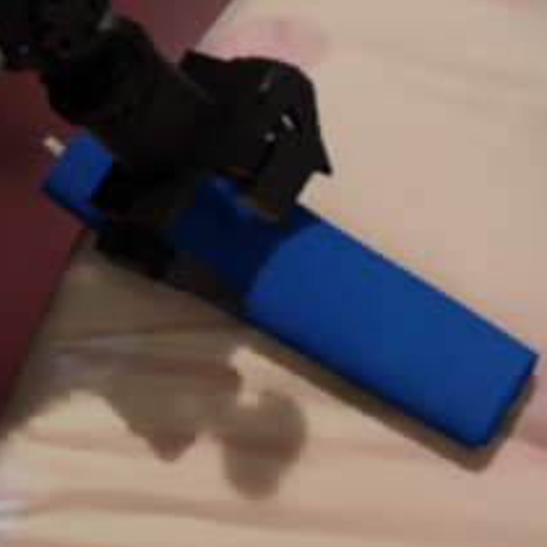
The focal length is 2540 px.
Operator: Compute the depth of the spot at pixel (386, 89) in camera coordinates. I need it in centimeters.
Robot: 148 cm
Operator: Tell me if the spot at pixel (201, 201) is beyond 61 cm from the camera. (Y/N)
Robot: Y
Operator: Could you work out the distance between the spot at pixel (386, 89) and the spot at pixel (321, 496) in centimeters?
Robot: 24 cm
Operator: the depth at the spot at pixel (144, 527) in centimeters?
Robot: 142 cm
Operator: How far is the spot at pixel (154, 183) away from the spot at pixel (201, 201) in centimeters?
Robot: 10 cm
